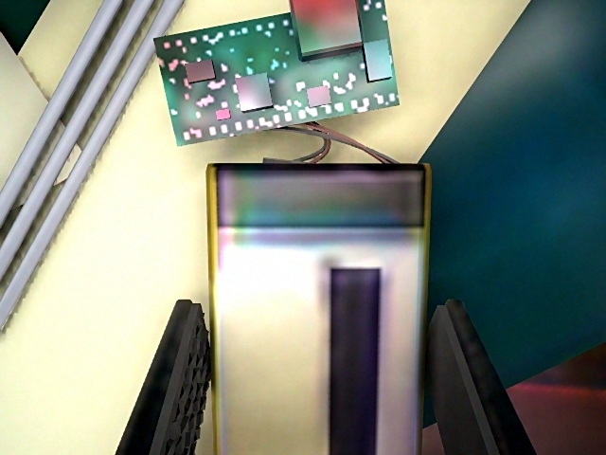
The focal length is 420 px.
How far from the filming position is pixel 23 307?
136mm

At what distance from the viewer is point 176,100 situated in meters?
0.095

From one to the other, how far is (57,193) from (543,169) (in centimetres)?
15.5

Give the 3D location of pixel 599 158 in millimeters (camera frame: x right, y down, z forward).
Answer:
(95, -22, 135)

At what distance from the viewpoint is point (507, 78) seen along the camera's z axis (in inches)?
5.20

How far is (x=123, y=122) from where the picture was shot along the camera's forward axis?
130mm

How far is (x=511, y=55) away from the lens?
13.1cm

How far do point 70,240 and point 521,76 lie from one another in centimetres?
15.2

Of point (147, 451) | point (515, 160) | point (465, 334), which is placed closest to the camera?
point (147, 451)

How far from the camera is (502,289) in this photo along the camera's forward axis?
13.9 centimetres

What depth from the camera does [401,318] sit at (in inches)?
4.27

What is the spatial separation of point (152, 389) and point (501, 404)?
0.228 feet

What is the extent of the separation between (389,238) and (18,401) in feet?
0.434

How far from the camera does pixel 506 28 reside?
0.128 meters

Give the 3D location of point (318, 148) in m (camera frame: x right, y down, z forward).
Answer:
(0.005, -0.025, 0.131)

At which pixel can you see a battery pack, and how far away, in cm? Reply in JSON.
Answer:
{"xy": [300, 385], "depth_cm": 11.0}

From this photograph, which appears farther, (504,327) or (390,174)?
(504,327)

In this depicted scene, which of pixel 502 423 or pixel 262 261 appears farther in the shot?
pixel 262 261
